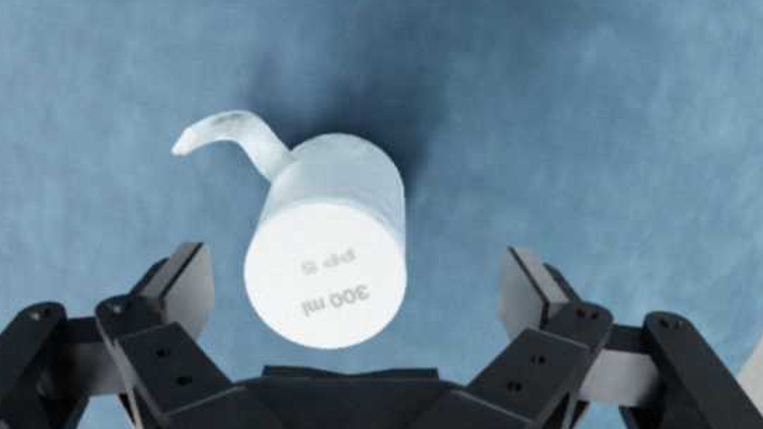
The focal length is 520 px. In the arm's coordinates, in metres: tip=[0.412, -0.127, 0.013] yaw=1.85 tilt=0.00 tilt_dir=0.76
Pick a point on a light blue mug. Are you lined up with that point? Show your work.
Light blue mug: at (302, 236)
Where the gripper would land: (357, 224)
Offset right in the image ≈ -0.021 m
Offset up in the image ≈ -0.005 m
Image right, in the arm's axes = (cos(yaw), sin(yaw)) = (cos(1.85), sin(1.85)) = (-0.276, 0.961)
Image up, in the arm's axes = (-sin(yaw), cos(yaw)) = (-0.961, -0.276)
Move = offset right × image right + offset up × image up = -0.021 × (-0.276, 0.961) + (-0.005) × (-0.961, -0.276) = (0.011, -0.019) m
New position = tip + move = (0.412, -0.127) + (0.011, -0.019) = (0.423, -0.146) m
Length of the move = √(0.011² + (-0.019)²) = 0.022 m
Lined up (within 0.02 m)? 0.022 ≥ 0.02, so no
